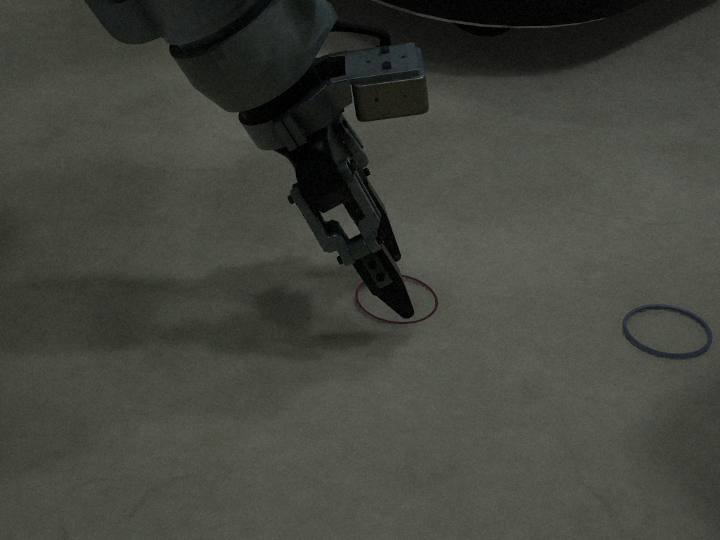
The camera's distance to the dark blue bangle near (631, 313) comes out to 32.1 inches.
The estimated depth of the surface at (342, 101) from the camera is 28.2 inches.
Measured from the camera, the surface at (360, 271) is 29.6 inches away.
The distance between the lens and the surface at (106, 10) is 26.7 inches.
The distance from the camera to the surface at (337, 65) is 29.2 inches.
The range from the camera to the surface at (255, 0) is 26.5 inches.
